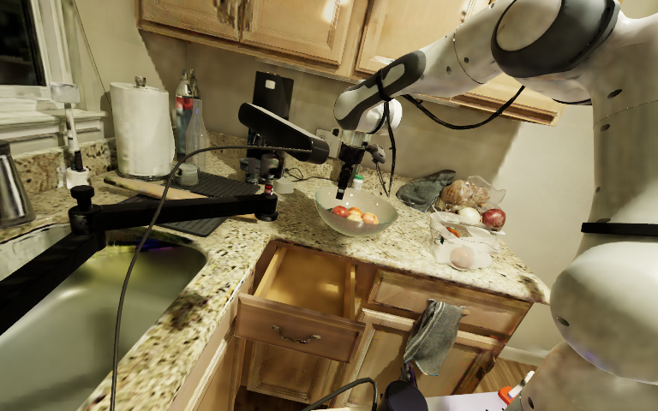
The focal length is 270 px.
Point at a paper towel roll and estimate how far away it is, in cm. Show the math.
Location: (140, 115)
Edge pixels: (139, 88), (149, 177)
Size in pixels = √((149 - 139)² + (177 - 88)²) = 90 px
Real size ≈ 28.9 cm
Depth = focal length × real size / size in pixels = 270 × 28.9 / 90 = 86.7 cm
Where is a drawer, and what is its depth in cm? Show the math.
Location: (413, 291)
Edge pixels: (371, 285), (520, 319)
Size in pixels = √((520 - 371)² + (319 - 285)²) = 153 px
Real size ≈ 49.5 cm
Depth = focal length × real size / size in pixels = 270 × 49.5 / 153 = 87.4 cm
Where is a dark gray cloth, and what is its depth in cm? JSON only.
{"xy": [412, 192], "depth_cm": 131.0}
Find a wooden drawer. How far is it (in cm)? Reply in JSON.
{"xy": [290, 318], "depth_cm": 63.8}
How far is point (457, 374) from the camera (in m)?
1.001
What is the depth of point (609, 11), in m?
0.273
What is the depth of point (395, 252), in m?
0.860
